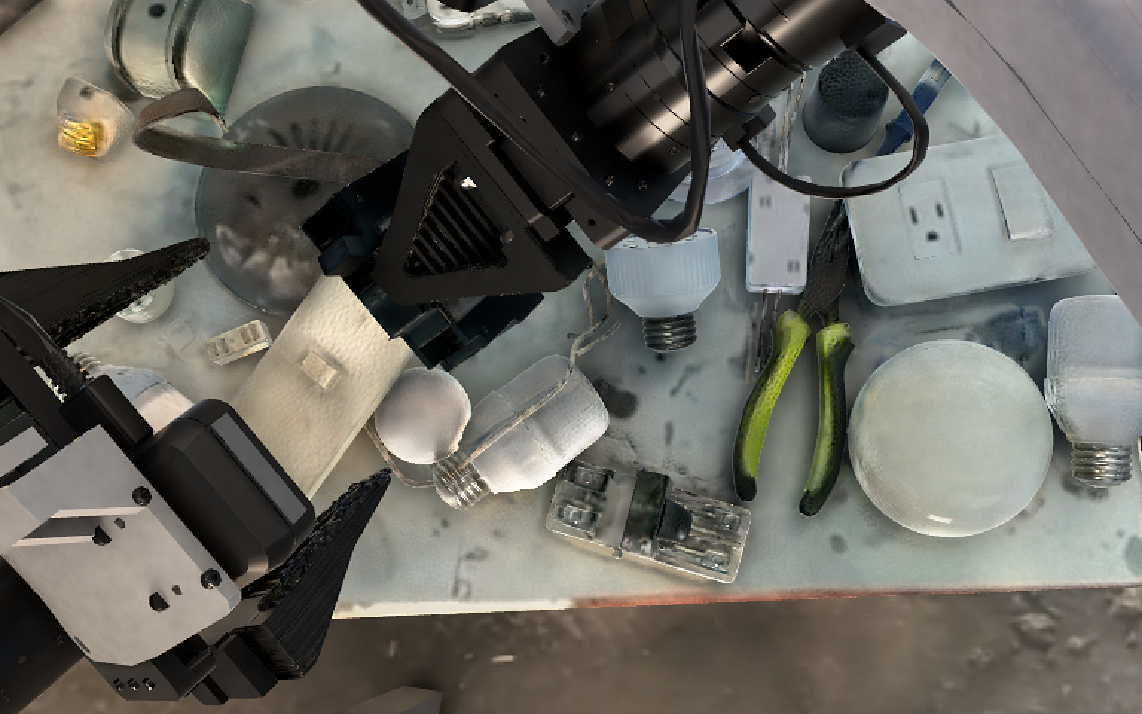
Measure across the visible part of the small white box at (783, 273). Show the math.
Physical size ≈ 2.9 cm
Edges: (746, 272), (807, 274)
Size in pixels = √((807 − 746)² + (274 − 272)²) = 61 px
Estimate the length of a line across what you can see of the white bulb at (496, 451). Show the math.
Physical size ≈ 8.6 cm
Edges: (437, 491), (593, 387)
Size in pixels = √((593 − 437)² + (491 − 387)²) = 187 px
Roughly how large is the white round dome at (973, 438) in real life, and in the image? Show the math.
Physical size ≈ 9.0 cm
Edges: (847, 438), (1052, 438)
Size in pixels = 1052 − 847 = 205 px
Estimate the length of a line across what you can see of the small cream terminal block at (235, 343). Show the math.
Physical size ≈ 3.1 cm
Edges: (209, 354), (269, 330)
Size in pixels = √((269 − 209)² + (354 − 330)²) = 65 px
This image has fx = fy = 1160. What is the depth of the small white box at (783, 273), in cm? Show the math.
Depth = focal length × physical size / size in pixels = 1160 × 2.9 / 61 = 55.1 cm
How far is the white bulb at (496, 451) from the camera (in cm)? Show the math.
Depth = focal length × physical size / size in pixels = 1160 × 8.6 / 187 = 53.3 cm
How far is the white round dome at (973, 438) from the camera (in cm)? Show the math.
Depth = focal length × physical size / size in pixels = 1160 × 9.0 / 205 = 50.9 cm
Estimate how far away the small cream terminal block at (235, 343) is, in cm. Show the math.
Depth = focal length × physical size / size in pixels = 1160 × 3.1 / 65 = 55.3 cm
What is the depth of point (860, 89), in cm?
56.0
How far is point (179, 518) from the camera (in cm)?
26.3
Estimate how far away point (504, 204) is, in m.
0.343
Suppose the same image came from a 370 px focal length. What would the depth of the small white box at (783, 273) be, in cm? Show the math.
Depth = focal length × physical size / size in pixels = 370 × 2.9 / 61 = 17.6 cm
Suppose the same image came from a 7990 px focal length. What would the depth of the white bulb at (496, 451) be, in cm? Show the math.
Depth = focal length × physical size / size in pixels = 7990 × 8.6 / 187 = 367.5 cm
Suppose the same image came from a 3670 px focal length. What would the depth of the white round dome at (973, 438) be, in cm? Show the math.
Depth = focal length × physical size / size in pixels = 3670 × 9.0 / 205 = 161.1 cm
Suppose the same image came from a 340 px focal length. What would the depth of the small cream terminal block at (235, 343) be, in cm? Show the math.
Depth = focal length × physical size / size in pixels = 340 × 3.1 / 65 = 16.2 cm
